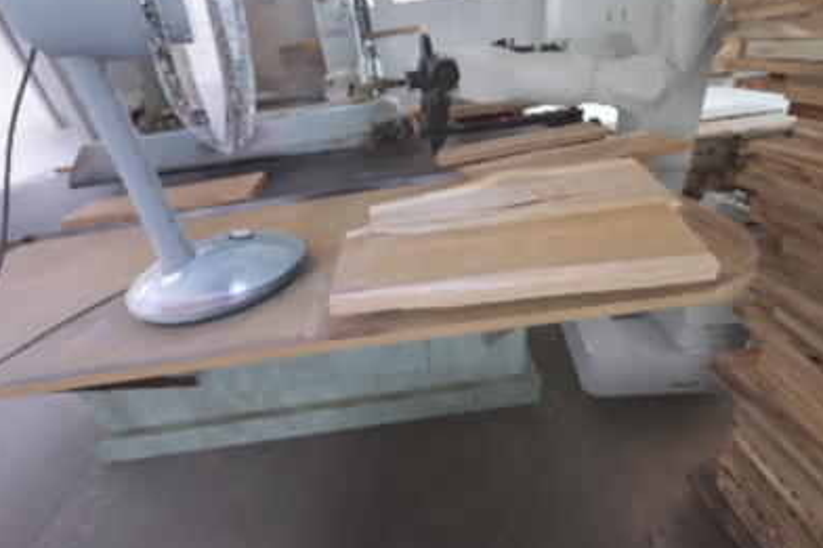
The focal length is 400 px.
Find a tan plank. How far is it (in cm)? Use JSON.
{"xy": [477, 267], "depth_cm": 51.9}
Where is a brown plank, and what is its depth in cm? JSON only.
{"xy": [462, 154], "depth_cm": 104.1}
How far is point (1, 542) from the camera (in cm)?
127.6
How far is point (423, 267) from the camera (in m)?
0.534
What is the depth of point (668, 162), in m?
1.111
